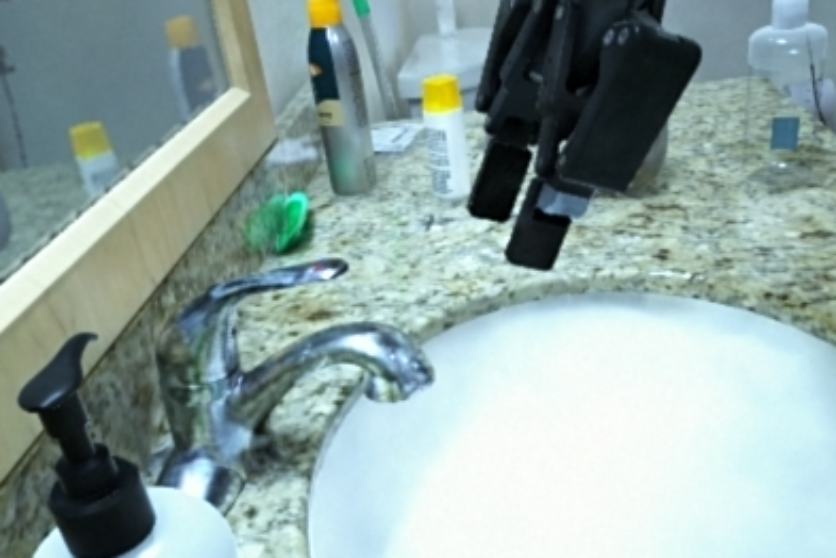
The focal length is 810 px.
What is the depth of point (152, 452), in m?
0.508
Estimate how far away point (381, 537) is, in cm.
59.7
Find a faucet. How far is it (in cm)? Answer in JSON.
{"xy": [201, 365], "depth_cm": 43.2}
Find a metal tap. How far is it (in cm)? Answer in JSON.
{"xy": [235, 456], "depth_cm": 46.0}
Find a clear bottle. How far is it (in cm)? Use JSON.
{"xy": [781, 152], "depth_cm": 68.7}
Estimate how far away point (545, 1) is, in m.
0.331
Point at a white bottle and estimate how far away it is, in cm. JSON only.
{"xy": [441, 139], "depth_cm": 77.3}
